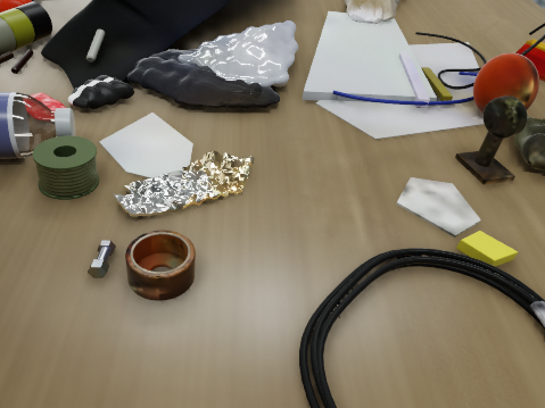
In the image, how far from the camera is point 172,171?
18.33 inches

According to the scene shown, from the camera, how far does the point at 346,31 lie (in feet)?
2.56

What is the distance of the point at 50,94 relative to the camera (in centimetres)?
55.7

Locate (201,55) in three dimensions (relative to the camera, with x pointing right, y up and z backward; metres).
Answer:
(-0.086, 0.181, -0.611)

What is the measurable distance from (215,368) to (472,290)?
208mm

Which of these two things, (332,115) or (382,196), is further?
(332,115)

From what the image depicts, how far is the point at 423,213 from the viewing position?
1.489ft

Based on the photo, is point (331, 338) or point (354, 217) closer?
point (331, 338)

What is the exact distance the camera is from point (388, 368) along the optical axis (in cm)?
32.5

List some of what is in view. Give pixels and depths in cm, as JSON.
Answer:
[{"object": "paper", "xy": [159, 143], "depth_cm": 49.9}, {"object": "yellow block", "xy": [501, 255], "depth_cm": 40.6}, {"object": "dark green ribbed cylinder", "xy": [55, 156], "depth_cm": 41.2}, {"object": "black cable coil", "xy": [513, 285], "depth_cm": 38.1}, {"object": "plastic bag", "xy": [241, 61], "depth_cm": 60.0}]

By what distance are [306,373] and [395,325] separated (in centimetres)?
8.1

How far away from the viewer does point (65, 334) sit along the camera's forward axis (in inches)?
12.58

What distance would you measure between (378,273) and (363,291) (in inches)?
0.69

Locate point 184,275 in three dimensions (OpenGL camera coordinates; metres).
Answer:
(-0.060, -0.049, -0.343)

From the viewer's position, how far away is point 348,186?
479mm

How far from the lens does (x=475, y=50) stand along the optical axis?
789 mm

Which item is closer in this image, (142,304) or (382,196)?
(142,304)

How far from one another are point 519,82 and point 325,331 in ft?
1.34
